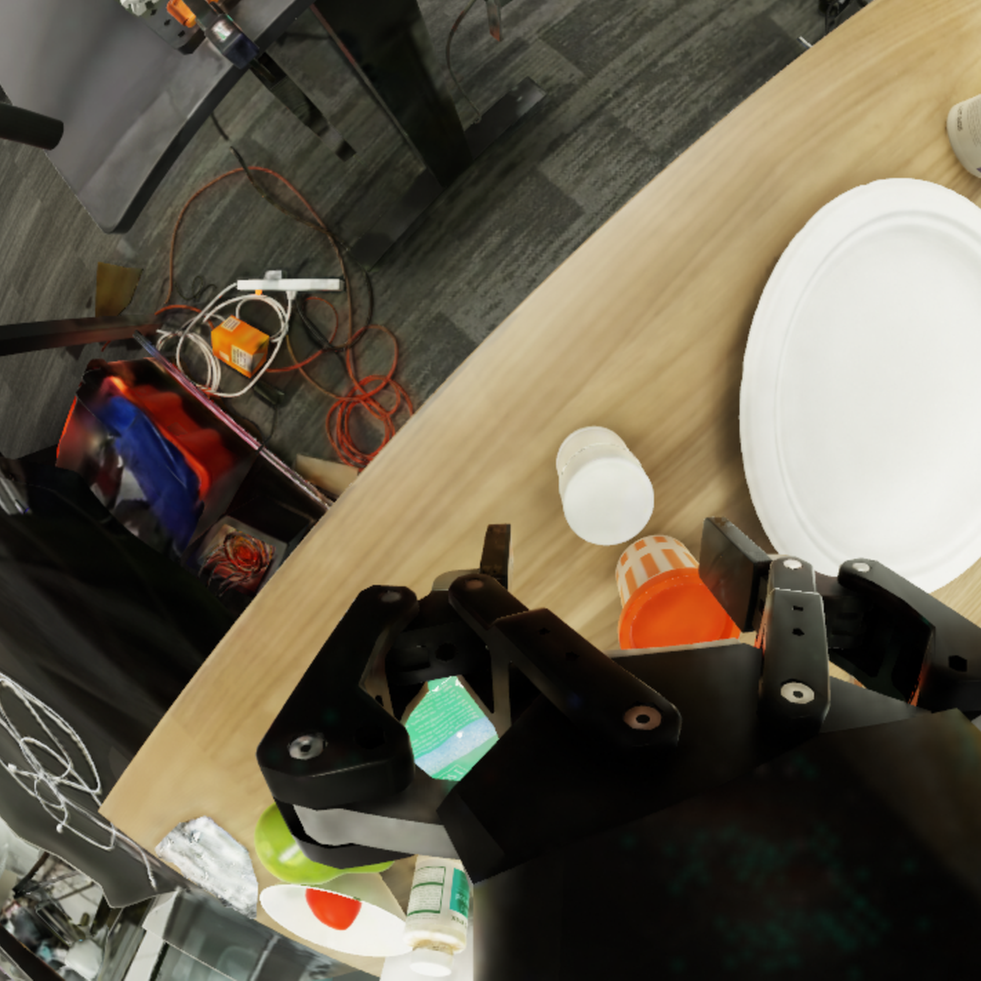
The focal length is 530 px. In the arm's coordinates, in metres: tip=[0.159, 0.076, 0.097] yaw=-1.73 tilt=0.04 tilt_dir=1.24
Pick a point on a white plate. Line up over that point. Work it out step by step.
White plate: pixel (885, 469)
Going straight down, the gripper lands at: (600, 526)
Error right in the image ~ 0.160 m
Error up in the image ~ 0.001 m
Image right, in the arm's axes = (cos(yaw), sin(yaw)) = (cos(-1.73), sin(-1.73)) = (-0.159, -0.987)
Image up, in the arm's axes = (-sin(yaw), cos(yaw)) = (0.987, -0.159)
Move = error right * image right + error up * image up = 0.160 * (-0.159, -0.987) + 0.001 * (0.987, -0.159) = (-0.024, -0.158) m
Goal = tip + move = (0.159, 0.076) + (-0.024, -0.158) = (0.135, -0.082) m
Distance to move = sqrt((-0.024)**2 + (-0.158)**2) = 0.160 m
Lined up to begin with (within 0.02 m)? 0.160 >= 0.02, so no
